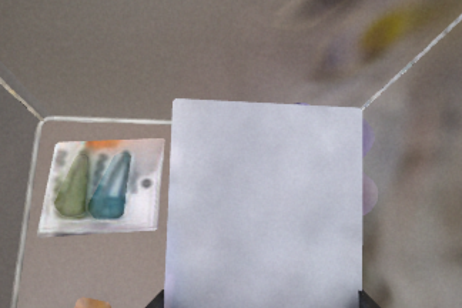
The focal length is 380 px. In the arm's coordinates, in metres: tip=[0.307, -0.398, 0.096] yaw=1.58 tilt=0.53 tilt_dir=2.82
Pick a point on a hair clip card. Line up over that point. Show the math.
Hair clip card: at (113, 170)
Spot straight below the gripper: (232, 263)
Gap right in the picture ≈ -0.078 m
Gap up in the picture ≈ 0.059 m
Picture right, in the arm's axes = (cos(yaw), sin(yaw)) = (cos(1.58), sin(1.58)) = (-0.009, 1.000)
Picture up, in the arm's axes = (-sin(yaw), cos(yaw)) = (-1.000, -0.009)
Move = gap right × picture right + gap up × picture up = -0.078 × (-0.009, 1.000) + 0.059 × (-1.000, -0.009) = (-0.058, -0.079) m
Goal = tip + move = (0.307, -0.398) + (-0.058, -0.079) = (0.249, -0.477) m
Length of the move = √((-0.058)² + (-0.079)²) = 0.098 m
Lined up already (within 0.02 m)? 0.098 ≥ 0.02, so no
